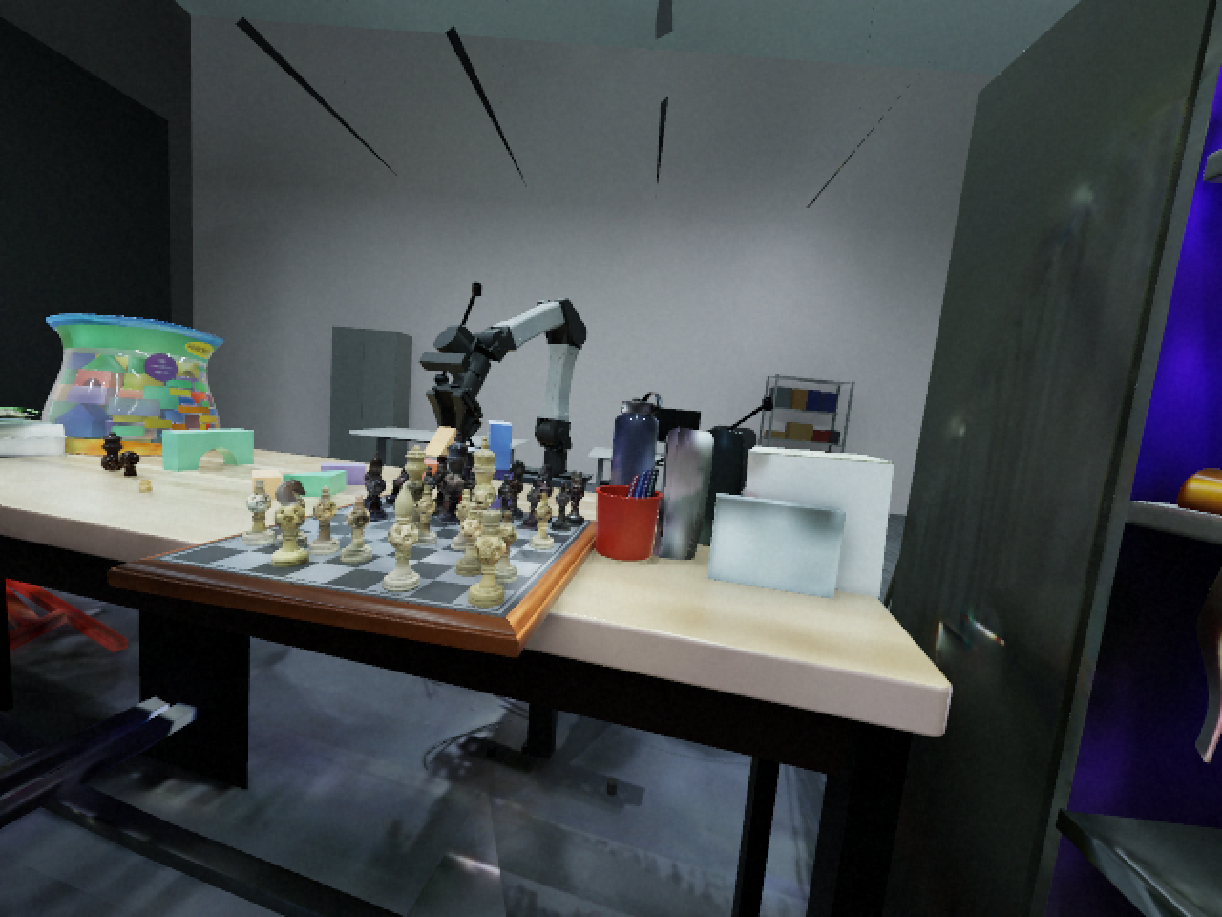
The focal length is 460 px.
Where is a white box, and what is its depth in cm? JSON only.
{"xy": [863, 574], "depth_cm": 53.8}
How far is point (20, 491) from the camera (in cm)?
66.4
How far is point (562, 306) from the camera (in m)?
1.126
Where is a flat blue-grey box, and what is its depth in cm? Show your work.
Location: (816, 532)
Opposite edges: (712, 537), (839, 553)
Apparent size = sqrt((839 - 712)^2 + (553 - 537)^2) = 128 px
Physical size: about 13.9 cm
Distance from the camera = focal length * physical size / apparent size = 460 * 13.9 / 128 = 50.0 cm
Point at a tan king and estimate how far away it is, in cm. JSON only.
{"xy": [482, 465], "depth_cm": 55.4}
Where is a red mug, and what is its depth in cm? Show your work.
Location: (636, 532)
Opposite edges: (595, 523), (656, 523)
Apparent size = 656 - 595 = 61 px
Physical size: about 7.8 cm
Distance from the camera = focal length * physical size / apparent size = 460 * 7.8 / 61 = 58.8 cm
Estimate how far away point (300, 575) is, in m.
0.410
